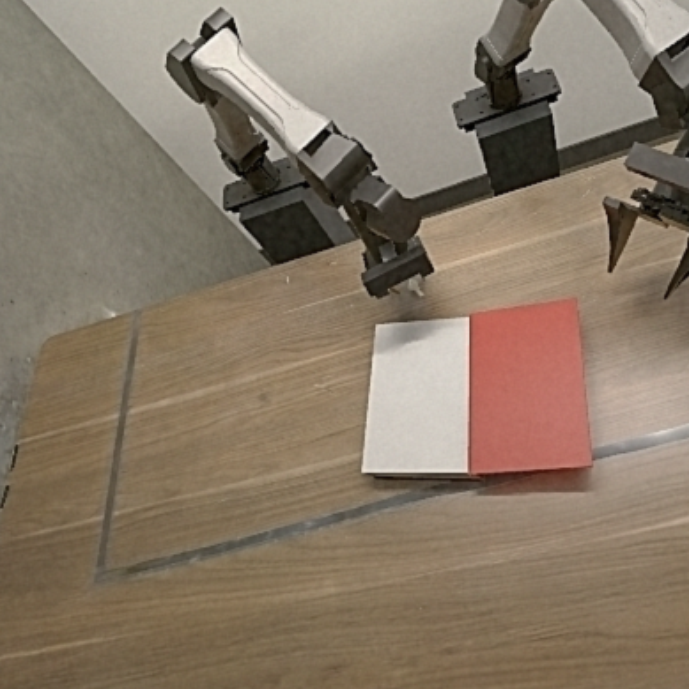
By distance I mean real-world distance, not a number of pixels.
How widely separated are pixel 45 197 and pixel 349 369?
0.874 m

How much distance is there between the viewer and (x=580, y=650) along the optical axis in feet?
1.984

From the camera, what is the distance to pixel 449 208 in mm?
2087

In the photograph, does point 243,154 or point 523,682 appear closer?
point 523,682

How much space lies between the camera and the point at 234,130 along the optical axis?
3.101 feet

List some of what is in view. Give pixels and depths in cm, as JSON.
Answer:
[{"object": "notebook", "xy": [424, 429], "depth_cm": 75.8}]

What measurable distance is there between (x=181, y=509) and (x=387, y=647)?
0.380 metres

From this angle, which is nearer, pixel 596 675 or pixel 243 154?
pixel 596 675

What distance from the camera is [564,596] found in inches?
24.93

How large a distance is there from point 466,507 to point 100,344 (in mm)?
780

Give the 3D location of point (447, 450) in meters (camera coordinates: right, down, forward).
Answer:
(0.142, 0.137, 0.731)

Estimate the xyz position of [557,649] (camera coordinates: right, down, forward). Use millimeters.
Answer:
(242, 337, 615)

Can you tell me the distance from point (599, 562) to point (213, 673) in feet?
1.663

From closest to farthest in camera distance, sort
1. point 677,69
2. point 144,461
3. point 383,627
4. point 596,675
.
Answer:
point 677,69 → point 596,675 → point 383,627 → point 144,461

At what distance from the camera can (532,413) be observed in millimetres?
695

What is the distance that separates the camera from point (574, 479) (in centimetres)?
68.1

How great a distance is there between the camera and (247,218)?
1.161 meters

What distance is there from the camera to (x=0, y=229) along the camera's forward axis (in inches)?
48.01
